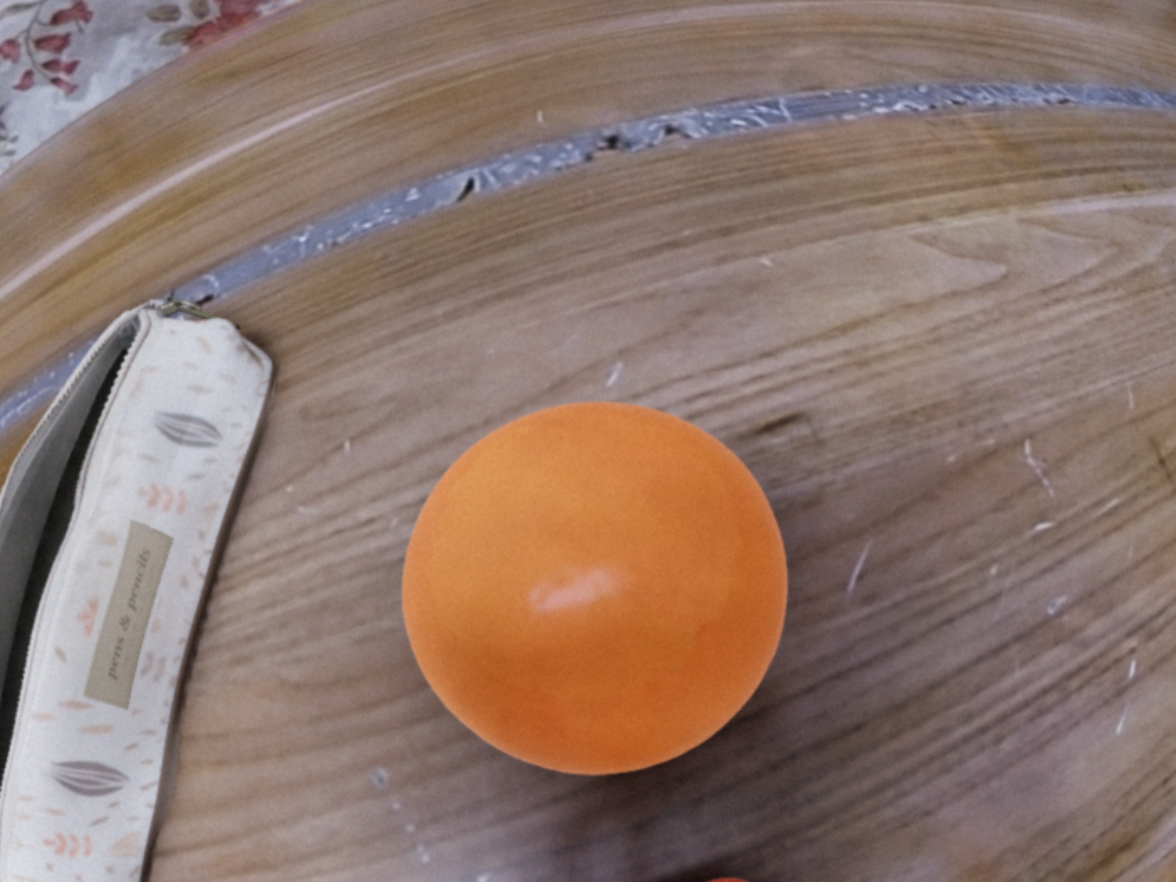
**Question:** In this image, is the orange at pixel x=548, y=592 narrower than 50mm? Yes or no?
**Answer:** No

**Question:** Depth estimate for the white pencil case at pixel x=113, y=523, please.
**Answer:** 145mm

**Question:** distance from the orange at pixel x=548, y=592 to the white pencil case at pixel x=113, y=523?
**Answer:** 139mm

